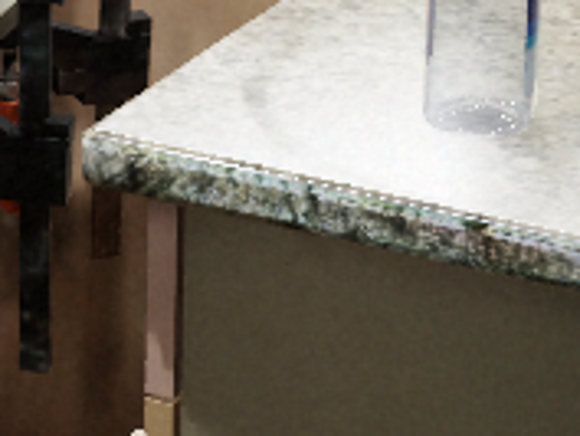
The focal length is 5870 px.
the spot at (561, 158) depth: 323 centimeters
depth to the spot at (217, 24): 389 centimeters
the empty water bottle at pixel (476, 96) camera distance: 324 centimeters
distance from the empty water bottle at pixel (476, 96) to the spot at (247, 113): 13 centimeters
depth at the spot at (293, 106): 329 centimeters
